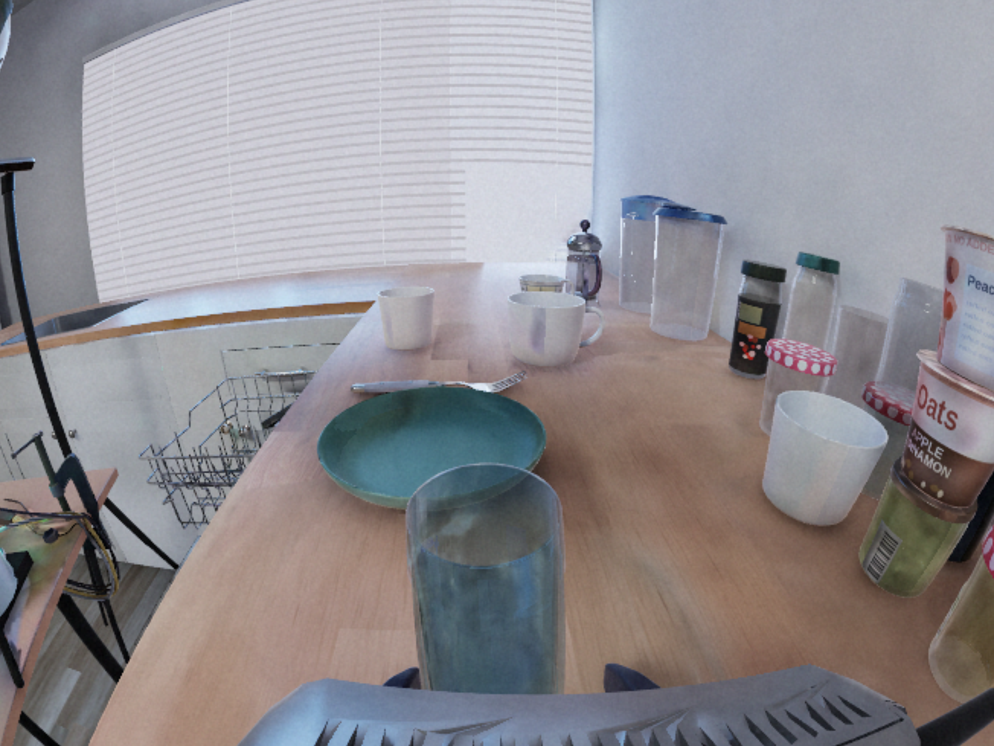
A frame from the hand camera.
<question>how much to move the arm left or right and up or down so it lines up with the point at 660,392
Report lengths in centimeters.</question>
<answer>right: 19.6 cm; up: 15.2 cm</answer>
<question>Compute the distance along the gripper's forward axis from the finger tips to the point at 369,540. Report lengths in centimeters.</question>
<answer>about 11.9 cm</answer>
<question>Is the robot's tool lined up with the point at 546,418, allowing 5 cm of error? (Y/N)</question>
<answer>N</answer>
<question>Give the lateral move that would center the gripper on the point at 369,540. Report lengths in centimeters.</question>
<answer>left: 9.0 cm</answer>
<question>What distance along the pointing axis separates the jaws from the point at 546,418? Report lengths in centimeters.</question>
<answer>about 28.1 cm</answer>
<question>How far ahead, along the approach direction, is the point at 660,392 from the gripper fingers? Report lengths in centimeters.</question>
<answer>about 34.2 cm</answer>
